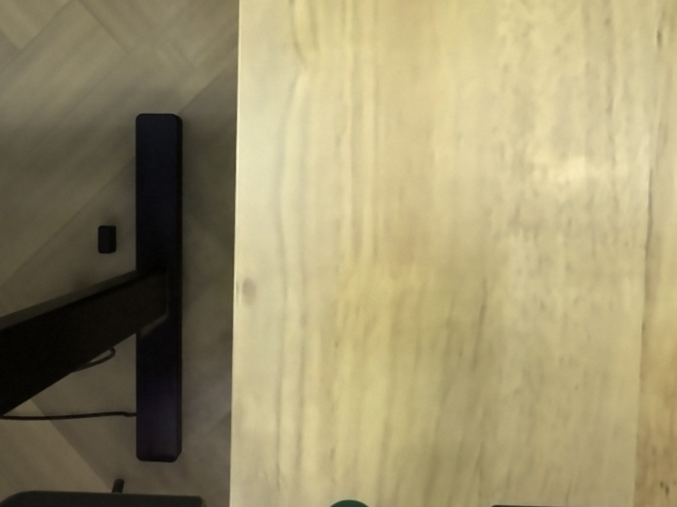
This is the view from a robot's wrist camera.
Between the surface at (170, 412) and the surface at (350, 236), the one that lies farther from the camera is the surface at (170, 412).
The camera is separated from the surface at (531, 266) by 171 mm.
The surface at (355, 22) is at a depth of 164 mm.
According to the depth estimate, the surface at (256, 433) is 184 mm from the camera.
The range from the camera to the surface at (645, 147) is 164 mm.
